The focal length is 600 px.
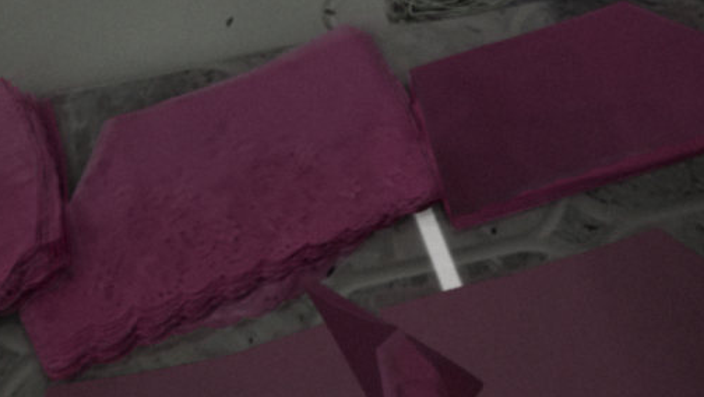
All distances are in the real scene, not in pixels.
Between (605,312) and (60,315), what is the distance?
0.880 ft

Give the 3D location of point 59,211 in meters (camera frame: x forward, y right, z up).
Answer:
(0.312, -0.148, -0.007)

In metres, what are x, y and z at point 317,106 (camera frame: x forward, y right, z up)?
(0.336, -0.018, 0.051)

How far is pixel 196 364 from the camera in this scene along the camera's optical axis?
291 mm

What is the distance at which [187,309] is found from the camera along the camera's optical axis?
29.7cm

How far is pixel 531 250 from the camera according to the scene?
306mm

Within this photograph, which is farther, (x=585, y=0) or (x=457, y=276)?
(x=585, y=0)

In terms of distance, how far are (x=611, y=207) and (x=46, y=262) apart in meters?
0.290

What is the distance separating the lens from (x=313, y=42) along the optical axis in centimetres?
35.4

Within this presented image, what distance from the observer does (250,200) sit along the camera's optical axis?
316 mm

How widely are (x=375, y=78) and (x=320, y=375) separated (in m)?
0.166

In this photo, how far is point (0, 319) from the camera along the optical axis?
30.6 cm

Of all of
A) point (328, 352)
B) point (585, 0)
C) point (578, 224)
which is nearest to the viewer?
point (328, 352)

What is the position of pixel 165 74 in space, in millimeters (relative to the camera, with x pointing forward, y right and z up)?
(358, -109, 73)

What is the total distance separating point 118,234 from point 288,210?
0.087 metres

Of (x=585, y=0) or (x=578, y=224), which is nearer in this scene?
(x=578, y=224)

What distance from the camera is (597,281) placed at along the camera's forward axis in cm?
29.7

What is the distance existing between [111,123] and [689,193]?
318 mm

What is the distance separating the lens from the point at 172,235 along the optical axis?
31.0 cm

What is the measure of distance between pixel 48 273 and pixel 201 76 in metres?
0.137

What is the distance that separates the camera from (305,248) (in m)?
0.303

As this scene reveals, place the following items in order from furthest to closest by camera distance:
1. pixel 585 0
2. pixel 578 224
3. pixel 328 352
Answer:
pixel 585 0 > pixel 578 224 > pixel 328 352
